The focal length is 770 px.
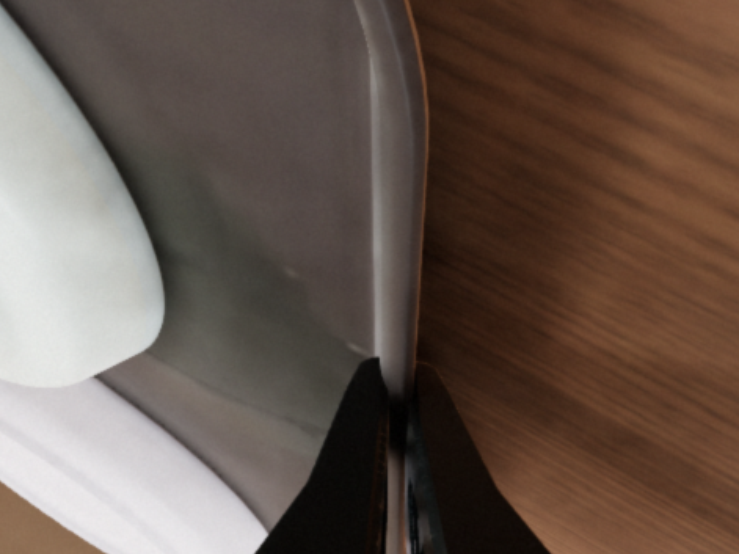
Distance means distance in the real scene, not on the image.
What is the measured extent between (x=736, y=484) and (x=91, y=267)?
0.398 feet

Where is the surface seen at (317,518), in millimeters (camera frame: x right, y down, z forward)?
(-6, 27, 86)

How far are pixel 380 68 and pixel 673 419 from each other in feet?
0.264

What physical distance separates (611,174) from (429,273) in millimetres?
40

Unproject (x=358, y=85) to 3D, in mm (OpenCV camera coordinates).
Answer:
(-1, -24, 96)

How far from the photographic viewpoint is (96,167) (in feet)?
0.452

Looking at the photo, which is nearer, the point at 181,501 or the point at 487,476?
the point at 487,476

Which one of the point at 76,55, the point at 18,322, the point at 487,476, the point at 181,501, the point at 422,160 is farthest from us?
the point at 181,501

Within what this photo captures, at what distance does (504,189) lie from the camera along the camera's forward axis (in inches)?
3.97

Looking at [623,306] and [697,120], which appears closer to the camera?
[697,120]

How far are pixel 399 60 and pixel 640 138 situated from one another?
3.4cm

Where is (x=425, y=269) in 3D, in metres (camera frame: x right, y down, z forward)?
(0.009, -0.001, 0.123)

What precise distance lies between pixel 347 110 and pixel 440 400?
44 mm

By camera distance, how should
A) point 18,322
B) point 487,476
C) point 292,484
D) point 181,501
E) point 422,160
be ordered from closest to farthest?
1. point 422,160
2. point 487,476
3. point 18,322
4. point 292,484
5. point 181,501

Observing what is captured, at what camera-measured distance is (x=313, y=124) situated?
0.348 ft

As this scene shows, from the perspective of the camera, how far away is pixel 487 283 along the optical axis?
0.386 ft

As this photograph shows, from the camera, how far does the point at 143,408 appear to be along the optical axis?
0.252 m

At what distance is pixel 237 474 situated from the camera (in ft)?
0.835

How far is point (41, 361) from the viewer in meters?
0.181

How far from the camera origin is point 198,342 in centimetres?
18.6

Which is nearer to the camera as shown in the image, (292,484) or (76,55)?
(76,55)

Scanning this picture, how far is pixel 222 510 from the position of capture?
26.9 cm
